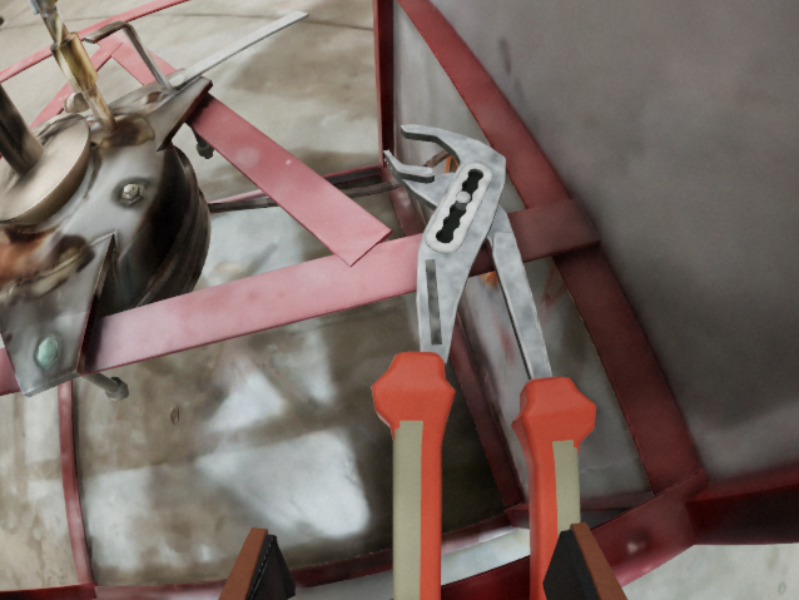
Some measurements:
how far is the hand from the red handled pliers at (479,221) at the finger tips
About 14.7 centimeters
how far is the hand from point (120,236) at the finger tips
About 20.9 centimeters
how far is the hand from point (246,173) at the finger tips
About 21.1 centimeters
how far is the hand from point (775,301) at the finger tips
About 14.2 centimeters
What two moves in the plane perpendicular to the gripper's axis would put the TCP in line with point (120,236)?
15.3 centimeters left, then 6.5 centimeters up
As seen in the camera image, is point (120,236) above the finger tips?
Yes
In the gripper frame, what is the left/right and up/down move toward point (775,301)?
12.3 centimeters right, then 6.2 centimeters up
